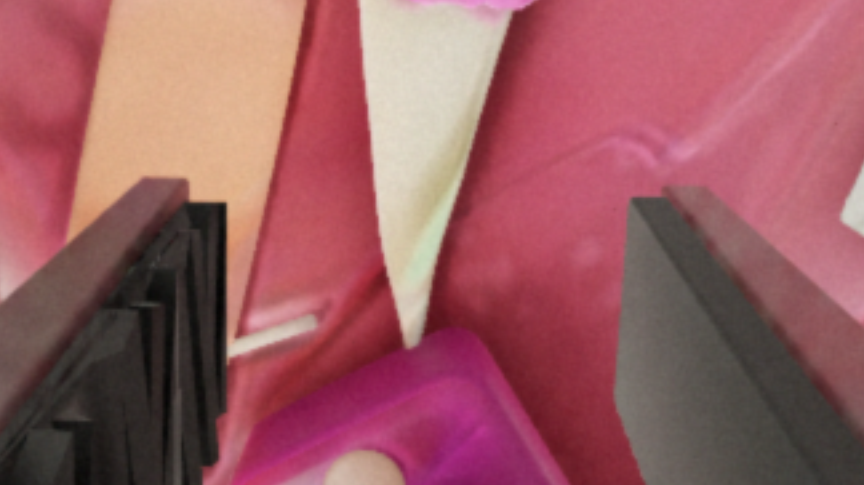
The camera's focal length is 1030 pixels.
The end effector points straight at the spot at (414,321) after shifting 0.2 centimeters to the left and 5.7 centimeters down.
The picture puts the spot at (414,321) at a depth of 22.0 centimeters.
